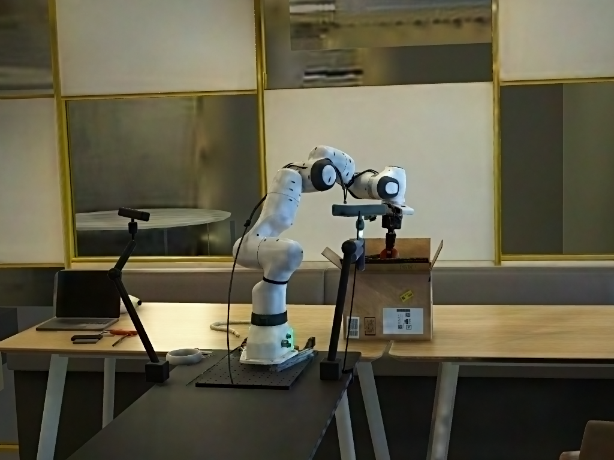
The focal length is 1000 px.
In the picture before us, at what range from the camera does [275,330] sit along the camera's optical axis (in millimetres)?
3224

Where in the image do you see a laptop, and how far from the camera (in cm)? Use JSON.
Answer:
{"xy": [92, 312], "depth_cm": 425.6}

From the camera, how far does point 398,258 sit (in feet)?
11.826

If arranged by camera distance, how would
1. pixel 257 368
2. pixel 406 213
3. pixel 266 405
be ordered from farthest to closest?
1. pixel 406 213
2. pixel 257 368
3. pixel 266 405

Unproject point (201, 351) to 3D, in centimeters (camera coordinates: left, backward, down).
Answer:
(37.5, -353.3, 43.0)

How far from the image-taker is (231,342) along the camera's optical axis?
378.0cm

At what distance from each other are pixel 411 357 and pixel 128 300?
40.00 inches

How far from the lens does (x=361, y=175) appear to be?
372.7 centimetres

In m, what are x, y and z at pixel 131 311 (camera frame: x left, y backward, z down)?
(0.558, -3.173, 0.260)

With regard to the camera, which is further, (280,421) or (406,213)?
(406,213)

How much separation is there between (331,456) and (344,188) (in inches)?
68.54

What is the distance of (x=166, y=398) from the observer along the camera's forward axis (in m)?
2.961

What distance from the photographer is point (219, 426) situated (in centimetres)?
268.0

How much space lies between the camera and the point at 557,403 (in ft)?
14.755

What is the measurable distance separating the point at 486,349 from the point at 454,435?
1163 mm

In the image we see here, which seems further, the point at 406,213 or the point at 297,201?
the point at 406,213

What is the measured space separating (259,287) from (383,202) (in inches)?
29.00

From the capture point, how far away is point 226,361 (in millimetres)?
3327
